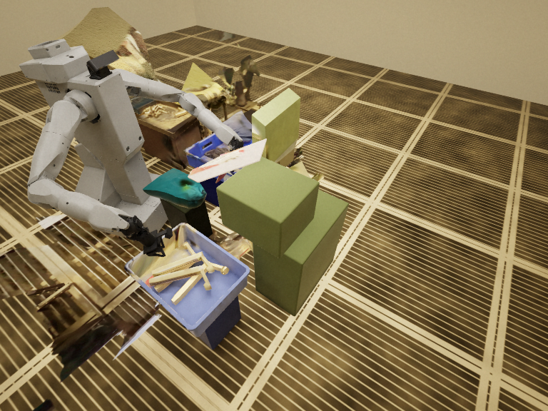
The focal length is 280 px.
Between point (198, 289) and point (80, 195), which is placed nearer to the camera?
point (80, 195)

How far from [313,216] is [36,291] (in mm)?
1747

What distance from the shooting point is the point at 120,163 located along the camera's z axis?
1691mm

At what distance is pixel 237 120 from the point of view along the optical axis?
2263 mm

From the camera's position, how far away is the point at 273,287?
1601 mm

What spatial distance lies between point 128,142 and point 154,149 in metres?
1.133

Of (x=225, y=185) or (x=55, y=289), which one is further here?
(x=55, y=289)

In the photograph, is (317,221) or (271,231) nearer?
(271,231)

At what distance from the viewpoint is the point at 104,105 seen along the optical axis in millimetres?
1421

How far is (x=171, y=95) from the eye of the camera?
1847 mm

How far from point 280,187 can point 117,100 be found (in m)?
1.006

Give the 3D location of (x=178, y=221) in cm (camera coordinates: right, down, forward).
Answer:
(-65.3, 10.9, 191.4)

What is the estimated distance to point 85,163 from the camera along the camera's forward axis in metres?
1.862

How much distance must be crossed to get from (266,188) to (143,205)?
3.678 feet

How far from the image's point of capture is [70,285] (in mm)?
1760

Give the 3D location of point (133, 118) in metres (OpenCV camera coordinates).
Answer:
(-0.813, -0.507, 1.630)

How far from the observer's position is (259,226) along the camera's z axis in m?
1.223

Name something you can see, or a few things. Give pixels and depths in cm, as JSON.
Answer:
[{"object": "long angular bar", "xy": [178, 295], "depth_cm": 134.4}, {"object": "teal cushion", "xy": [168, 184], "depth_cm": 171.9}]
